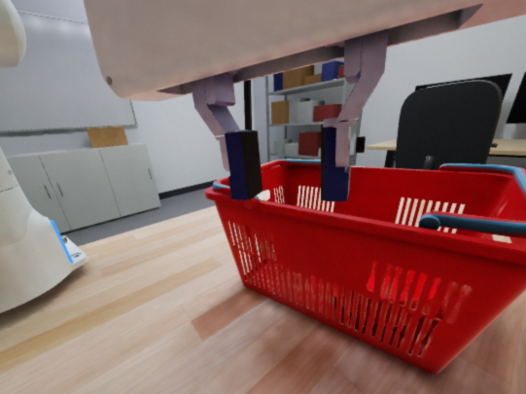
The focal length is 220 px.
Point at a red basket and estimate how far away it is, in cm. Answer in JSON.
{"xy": [316, 237], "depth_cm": 20.0}
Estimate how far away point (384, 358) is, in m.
0.215
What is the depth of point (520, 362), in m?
0.204
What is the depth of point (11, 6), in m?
0.260
